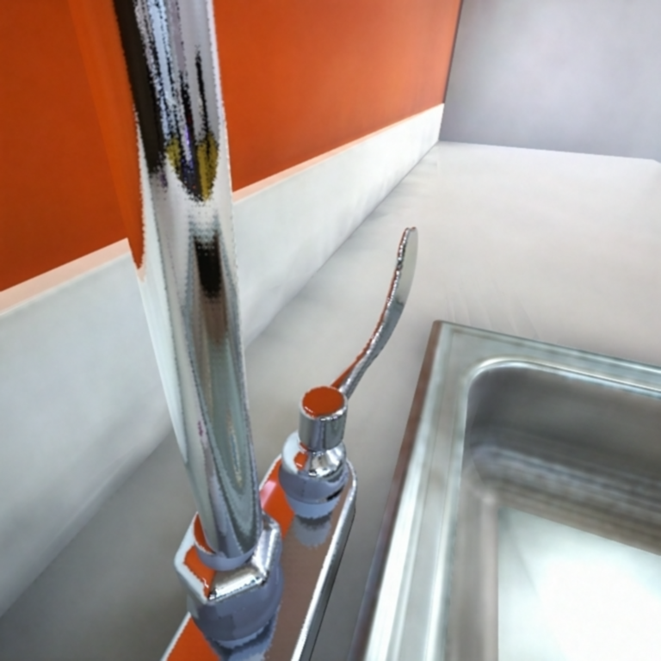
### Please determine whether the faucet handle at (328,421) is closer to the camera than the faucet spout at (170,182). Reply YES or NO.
NO

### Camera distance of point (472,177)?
Point (472,177) is at a depth of 80.1 cm.

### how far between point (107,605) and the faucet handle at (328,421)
Measured in 3D, the distance from point (107,605) to the faucet handle at (328,421) is 11.0 cm.

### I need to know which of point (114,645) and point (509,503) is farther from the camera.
In terms of distance to the camera, between point (114,645) and point (509,503) the larger belongs to point (509,503).

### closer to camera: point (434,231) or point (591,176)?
Of point (434,231) and point (591,176), the camera is closer to point (434,231).

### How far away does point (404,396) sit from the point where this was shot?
Point (404,396) sits 24.7 cm from the camera.

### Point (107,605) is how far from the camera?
The camera depth at point (107,605) is 14.5 cm.

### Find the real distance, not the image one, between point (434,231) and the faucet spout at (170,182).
distance from point (434,231) to the faucet spout at (170,182) is roughly 50.0 cm

